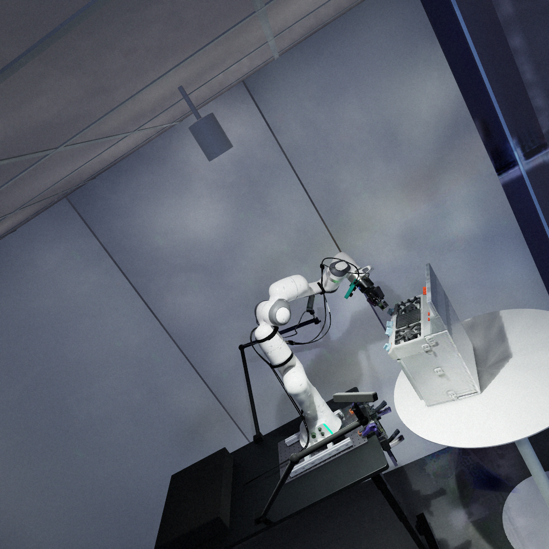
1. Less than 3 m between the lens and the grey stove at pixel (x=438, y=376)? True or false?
true
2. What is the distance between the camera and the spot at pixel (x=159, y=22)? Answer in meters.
0.73 m
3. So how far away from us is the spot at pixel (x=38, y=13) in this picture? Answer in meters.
0.47 m
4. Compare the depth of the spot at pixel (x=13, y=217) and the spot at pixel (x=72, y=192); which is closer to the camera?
the spot at pixel (x=13, y=217)
